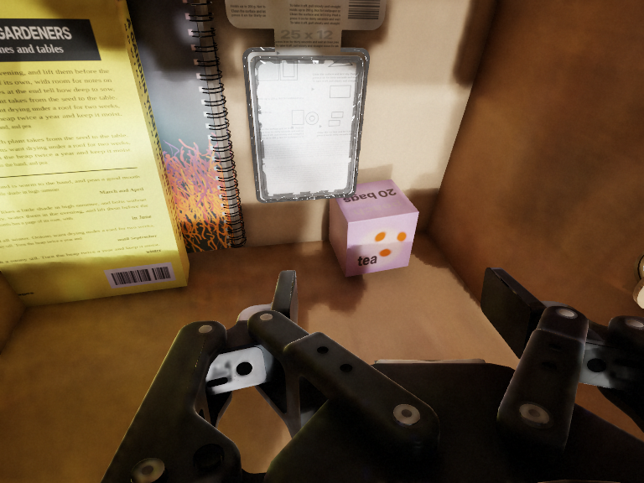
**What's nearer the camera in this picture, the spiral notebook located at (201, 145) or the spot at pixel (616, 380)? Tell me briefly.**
The spot at pixel (616, 380) sits closer.

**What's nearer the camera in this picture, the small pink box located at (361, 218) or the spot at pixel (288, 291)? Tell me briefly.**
The spot at pixel (288, 291) sits closer.

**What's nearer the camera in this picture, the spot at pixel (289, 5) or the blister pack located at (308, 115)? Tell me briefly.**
The spot at pixel (289, 5) sits closer.

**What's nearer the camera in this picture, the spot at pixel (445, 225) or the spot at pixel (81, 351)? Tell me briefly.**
The spot at pixel (81, 351) sits closer.

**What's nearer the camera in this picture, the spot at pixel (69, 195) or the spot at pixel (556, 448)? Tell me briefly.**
The spot at pixel (556, 448) sits closer.

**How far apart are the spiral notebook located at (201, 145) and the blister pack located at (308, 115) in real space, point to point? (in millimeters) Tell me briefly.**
I get 83 millimetres.

